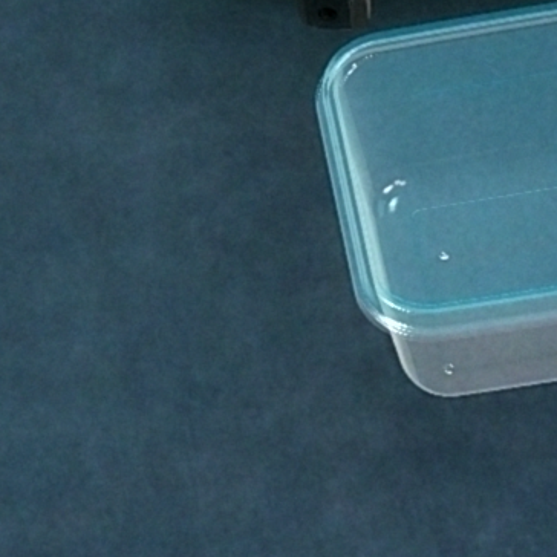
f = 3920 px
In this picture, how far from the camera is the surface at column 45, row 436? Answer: 1150 mm.
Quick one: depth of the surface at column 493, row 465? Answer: 1133 mm.
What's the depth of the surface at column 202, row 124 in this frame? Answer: 1221 mm.
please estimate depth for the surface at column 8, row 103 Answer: 1232 mm.
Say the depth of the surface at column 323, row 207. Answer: 1197 mm.
